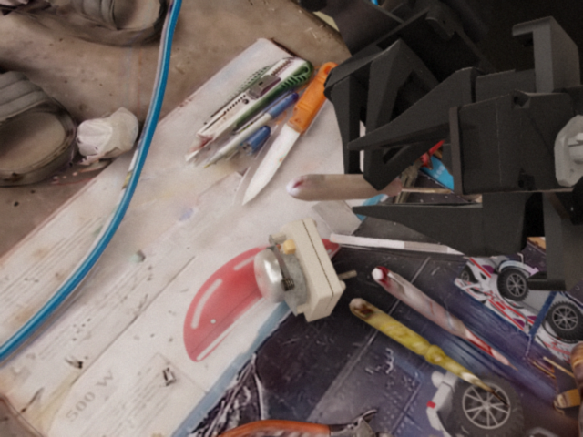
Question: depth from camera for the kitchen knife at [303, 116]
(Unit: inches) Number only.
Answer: 20.7

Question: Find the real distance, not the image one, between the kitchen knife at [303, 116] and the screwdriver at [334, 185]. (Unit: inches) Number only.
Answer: 9.3

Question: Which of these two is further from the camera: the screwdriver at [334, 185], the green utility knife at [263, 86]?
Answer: green utility knife

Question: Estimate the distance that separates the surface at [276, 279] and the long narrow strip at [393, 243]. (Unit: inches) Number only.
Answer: 4.9

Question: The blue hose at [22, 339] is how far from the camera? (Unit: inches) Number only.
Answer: 15.5

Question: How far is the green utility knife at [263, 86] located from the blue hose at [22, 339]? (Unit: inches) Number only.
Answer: 11.8

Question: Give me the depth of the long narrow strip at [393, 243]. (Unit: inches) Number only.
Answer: 18.6

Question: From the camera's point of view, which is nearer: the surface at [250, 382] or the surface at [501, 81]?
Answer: surface at [501, 81]

